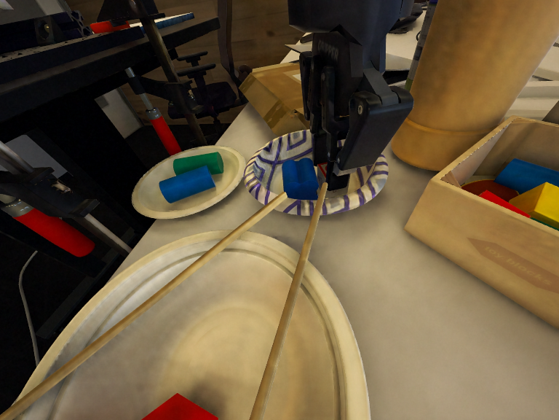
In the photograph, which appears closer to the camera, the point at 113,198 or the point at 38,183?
the point at 38,183

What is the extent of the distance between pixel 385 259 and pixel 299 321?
94 millimetres

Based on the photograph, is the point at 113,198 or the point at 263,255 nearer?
the point at 263,255

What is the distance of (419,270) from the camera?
16.4 centimetres

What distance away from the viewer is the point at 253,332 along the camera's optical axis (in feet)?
0.475

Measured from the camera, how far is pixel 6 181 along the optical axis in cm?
14.5

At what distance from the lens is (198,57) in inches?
60.54

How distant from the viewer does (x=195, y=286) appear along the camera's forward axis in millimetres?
155

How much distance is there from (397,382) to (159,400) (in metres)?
0.147

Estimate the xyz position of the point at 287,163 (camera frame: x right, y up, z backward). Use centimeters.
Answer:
(0.9, 5.1, -22.1)

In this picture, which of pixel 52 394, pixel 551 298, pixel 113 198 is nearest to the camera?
pixel 52 394

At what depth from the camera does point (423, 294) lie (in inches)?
6.00

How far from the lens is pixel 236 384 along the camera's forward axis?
12.6cm

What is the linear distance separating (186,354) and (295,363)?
76 mm

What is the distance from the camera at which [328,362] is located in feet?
0.317

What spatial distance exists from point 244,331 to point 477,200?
7.00 inches

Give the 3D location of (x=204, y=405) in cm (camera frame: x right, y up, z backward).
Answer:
(-4.5, -11.7, -12.2)

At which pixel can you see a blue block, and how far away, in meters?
[175,191], 0.241 meters
